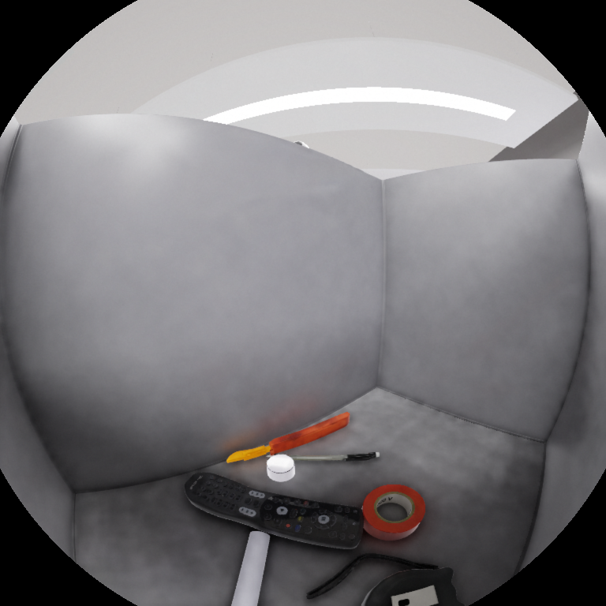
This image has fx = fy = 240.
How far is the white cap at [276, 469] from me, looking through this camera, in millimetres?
about 231 mm
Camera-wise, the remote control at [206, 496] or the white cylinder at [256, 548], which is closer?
the white cylinder
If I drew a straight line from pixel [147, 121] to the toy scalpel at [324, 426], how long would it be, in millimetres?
about 444 mm
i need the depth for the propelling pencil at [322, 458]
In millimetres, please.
about 263 mm
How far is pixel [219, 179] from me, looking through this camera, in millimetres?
about 223 mm
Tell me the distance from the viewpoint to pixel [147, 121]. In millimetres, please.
about 159 mm
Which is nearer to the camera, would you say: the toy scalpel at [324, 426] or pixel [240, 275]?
pixel [240, 275]
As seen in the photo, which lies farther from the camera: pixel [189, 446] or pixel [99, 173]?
pixel [189, 446]
